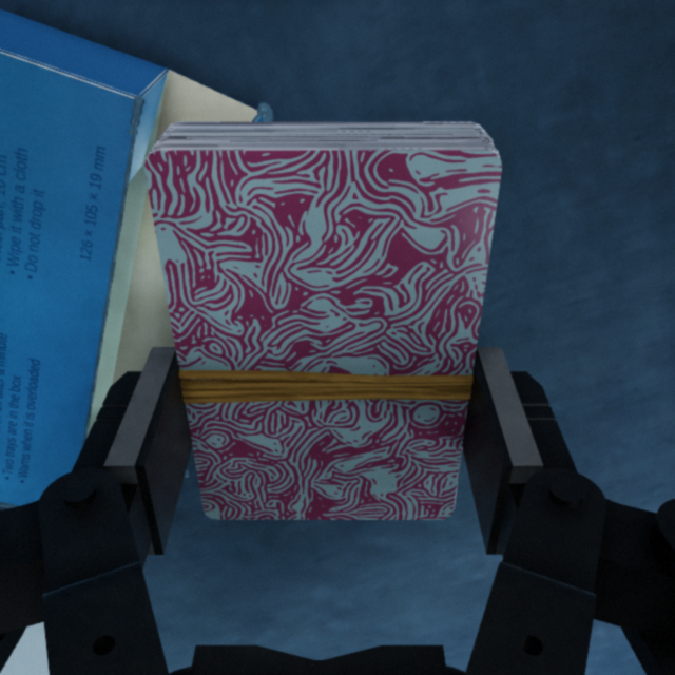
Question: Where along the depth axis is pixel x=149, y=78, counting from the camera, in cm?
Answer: around 15.3 centimetres

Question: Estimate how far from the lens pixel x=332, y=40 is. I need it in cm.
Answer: around 16.4 centimetres

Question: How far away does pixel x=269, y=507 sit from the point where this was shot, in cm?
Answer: around 15.7 centimetres

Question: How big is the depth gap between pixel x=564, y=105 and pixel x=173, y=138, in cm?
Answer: around 5.9 centimetres

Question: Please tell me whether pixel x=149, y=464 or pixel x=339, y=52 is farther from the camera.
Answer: pixel x=339, y=52

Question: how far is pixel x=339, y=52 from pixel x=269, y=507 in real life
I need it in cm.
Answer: around 11.1 centimetres

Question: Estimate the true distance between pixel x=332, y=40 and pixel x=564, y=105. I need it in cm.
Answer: around 6.1 centimetres

